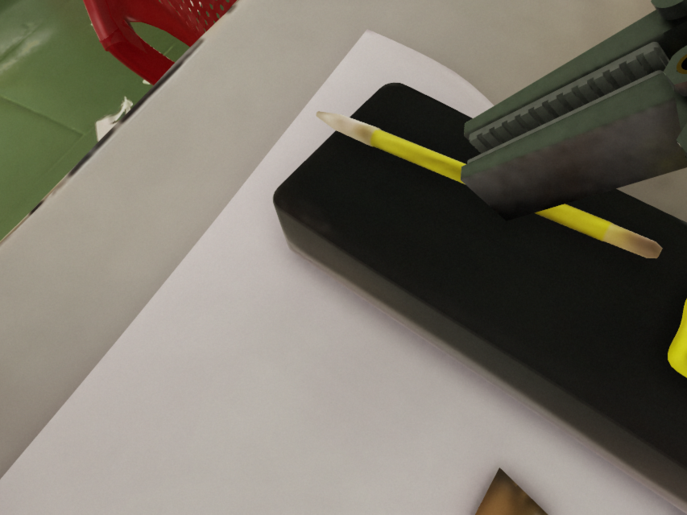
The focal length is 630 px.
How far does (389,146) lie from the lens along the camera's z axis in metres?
0.20

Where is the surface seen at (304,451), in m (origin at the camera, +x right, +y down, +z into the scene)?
(-0.013, 0.065, 0.210)

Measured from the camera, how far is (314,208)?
22.0 cm

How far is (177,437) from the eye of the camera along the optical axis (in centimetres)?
21.8

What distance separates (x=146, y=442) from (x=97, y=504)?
0.02 metres

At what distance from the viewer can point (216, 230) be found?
261mm

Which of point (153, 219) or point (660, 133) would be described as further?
point (153, 219)

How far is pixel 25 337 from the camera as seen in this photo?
247mm

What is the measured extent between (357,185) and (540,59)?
0.13 m

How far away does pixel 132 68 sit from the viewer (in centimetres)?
76.3

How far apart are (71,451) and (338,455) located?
0.09 metres

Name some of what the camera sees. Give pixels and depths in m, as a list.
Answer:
- yellow pencil (409, 147): 0.200 m

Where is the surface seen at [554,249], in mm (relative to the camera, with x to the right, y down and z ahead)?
(68, -2, 201)

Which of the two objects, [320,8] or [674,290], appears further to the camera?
[320,8]

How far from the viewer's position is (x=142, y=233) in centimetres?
26.7

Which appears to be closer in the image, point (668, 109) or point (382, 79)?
point (668, 109)

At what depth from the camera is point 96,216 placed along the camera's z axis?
0.900 ft

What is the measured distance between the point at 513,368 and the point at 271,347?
89mm
